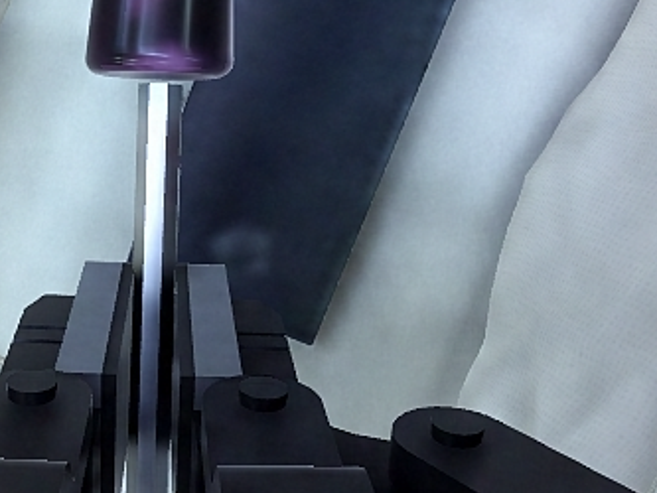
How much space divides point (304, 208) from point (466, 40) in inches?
2.70

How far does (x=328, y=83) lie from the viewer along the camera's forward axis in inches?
12.79

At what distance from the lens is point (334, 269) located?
13.23 inches

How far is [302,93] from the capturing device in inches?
12.78

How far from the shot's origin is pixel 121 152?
0.342m

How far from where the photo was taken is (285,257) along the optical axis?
33.4 centimetres

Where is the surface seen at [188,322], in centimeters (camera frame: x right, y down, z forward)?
(-1.6, 0.9, 13.6)

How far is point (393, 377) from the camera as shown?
364mm

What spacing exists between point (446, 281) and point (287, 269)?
0.053 meters

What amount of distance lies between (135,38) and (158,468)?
0.055 m

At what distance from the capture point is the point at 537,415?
0.288 m

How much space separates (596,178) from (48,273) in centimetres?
15.8

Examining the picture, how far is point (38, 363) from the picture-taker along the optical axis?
131mm

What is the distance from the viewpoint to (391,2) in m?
0.322

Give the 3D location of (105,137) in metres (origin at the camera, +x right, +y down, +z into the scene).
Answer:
(-0.065, -0.032, 0.341)

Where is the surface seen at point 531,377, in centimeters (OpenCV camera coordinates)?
(4.9, 3.2, 29.5)

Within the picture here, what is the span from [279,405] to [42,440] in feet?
0.077
